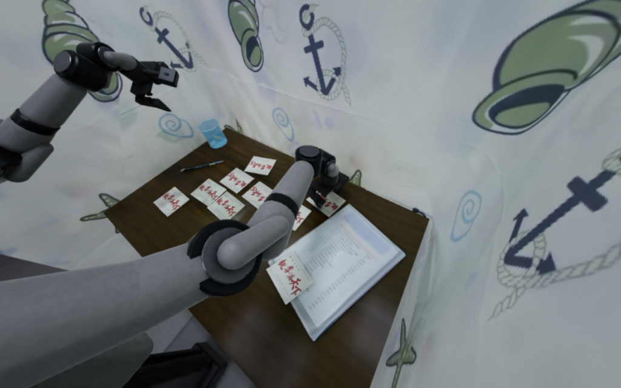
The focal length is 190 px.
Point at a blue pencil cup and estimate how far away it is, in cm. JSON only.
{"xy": [213, 133], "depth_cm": 81.9}
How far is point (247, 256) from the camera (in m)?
0.212
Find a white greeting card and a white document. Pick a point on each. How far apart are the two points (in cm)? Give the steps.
White greeting card: pixel (285, 279), depth: about 51.9 cm
White document: pixel (350, 246), depth: about 55.9 cm
Difference across the image: about 20.3 cm
Depth difference = 55.9 - 51.9 = 4.0 cm
Straight-line distance = sqrt(difference across the image^2 + depth difference^2) = sqrt(20.3^2 + 4.0^2) = 20.7 cm
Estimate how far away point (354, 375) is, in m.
0.404
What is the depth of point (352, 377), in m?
0.402
